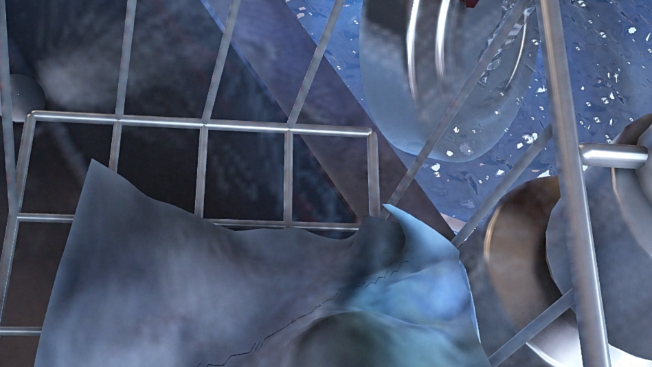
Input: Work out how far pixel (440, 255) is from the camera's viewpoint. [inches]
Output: 6.0
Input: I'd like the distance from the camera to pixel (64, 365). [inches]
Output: 6.4
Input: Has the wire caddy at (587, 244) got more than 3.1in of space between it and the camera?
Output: Yes
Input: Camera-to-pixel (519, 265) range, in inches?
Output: 6.3
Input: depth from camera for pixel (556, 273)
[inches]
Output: 5.8
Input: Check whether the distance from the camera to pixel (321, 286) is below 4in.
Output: No
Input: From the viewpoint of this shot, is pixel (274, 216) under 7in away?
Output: No
